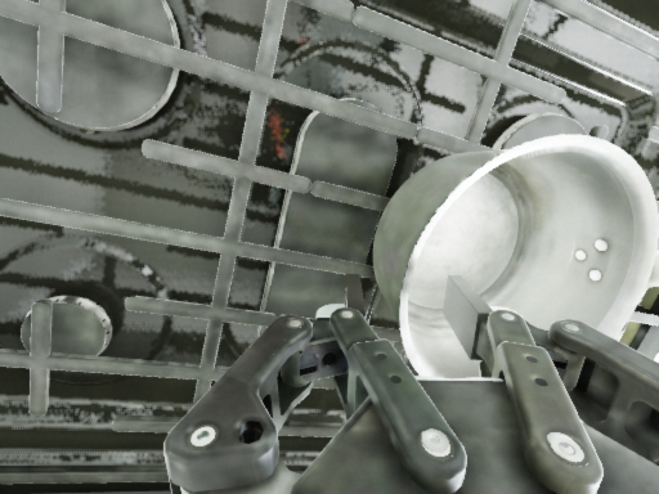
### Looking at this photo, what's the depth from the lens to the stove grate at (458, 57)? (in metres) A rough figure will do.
Depth: 0.21 metres.

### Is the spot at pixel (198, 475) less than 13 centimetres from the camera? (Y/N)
Y

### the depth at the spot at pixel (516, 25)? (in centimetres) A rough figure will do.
Somewhere near 21 centimetres.

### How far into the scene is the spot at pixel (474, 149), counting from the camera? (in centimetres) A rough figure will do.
It's about 23 centimetres away.

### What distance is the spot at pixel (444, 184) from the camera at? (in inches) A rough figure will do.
Somewhere near 7 inches.

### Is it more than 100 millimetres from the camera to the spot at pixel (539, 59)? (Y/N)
Y

